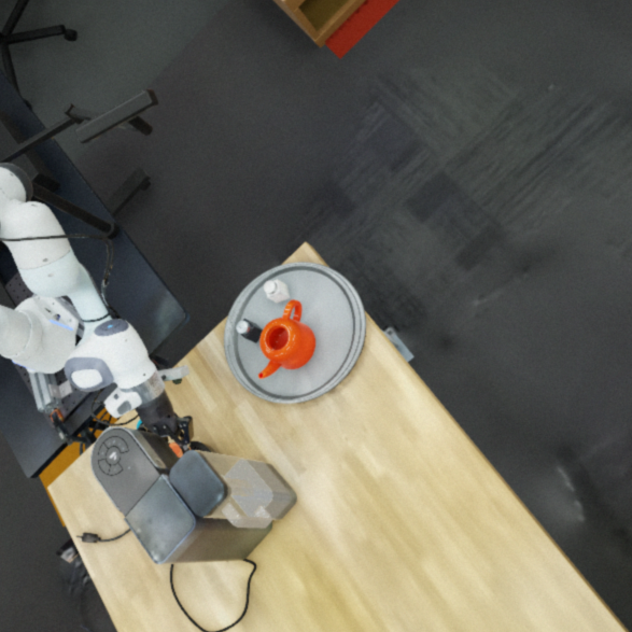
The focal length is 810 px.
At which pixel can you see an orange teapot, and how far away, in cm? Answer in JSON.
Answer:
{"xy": [284, 333], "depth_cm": 183.5}

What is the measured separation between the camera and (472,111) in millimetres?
2604

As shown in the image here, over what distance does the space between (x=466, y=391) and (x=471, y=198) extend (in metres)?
0.605

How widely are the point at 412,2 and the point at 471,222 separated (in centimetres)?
85.1

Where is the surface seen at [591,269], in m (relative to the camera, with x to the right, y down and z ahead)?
(0.784, -0.132, 2.325)

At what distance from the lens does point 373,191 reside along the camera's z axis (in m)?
2.686

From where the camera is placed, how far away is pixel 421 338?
98.05 inches

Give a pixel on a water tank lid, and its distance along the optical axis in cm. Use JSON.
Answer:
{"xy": [198, 473], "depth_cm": 149.6}

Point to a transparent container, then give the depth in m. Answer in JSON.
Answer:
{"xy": [244, 500], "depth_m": 1.538}

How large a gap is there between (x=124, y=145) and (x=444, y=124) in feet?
4.320

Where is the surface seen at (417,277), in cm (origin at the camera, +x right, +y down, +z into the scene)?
(31.7, -12.2, 254.6)

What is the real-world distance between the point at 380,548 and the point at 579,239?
1186 mm

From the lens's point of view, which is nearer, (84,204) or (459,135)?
(84,204)

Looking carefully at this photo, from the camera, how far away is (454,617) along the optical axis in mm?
1540

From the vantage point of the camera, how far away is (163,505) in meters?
1.511

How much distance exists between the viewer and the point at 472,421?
7.755ft

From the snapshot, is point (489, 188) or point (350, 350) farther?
point (489, 188)

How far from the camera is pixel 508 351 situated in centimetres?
236.8

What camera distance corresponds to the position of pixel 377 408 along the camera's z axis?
1.707m

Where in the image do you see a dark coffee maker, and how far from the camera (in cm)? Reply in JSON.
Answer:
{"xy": [141, 489], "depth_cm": 154.0}

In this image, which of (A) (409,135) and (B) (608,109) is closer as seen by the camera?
(B) (608,109)
